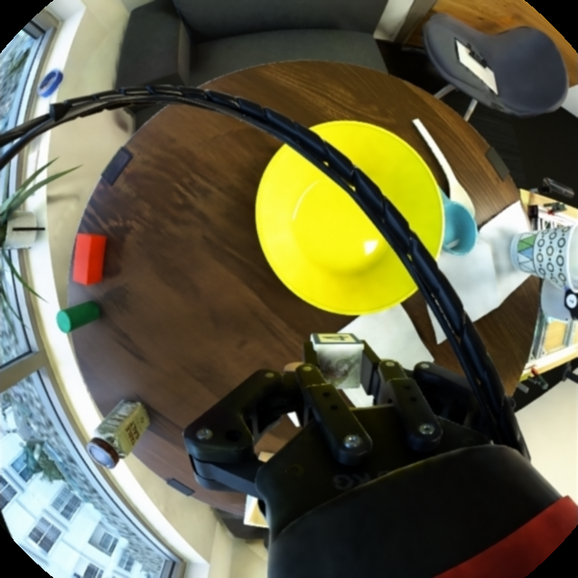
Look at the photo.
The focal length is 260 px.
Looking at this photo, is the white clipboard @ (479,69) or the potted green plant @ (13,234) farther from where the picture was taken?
The white clipboard is farther.
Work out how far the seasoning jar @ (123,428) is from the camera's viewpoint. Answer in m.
0.243 m.
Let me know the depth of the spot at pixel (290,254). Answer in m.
It's about 0.245 m away.
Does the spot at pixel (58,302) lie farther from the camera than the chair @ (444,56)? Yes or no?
No.
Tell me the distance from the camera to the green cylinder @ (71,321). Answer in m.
Approximately 0.225 m.
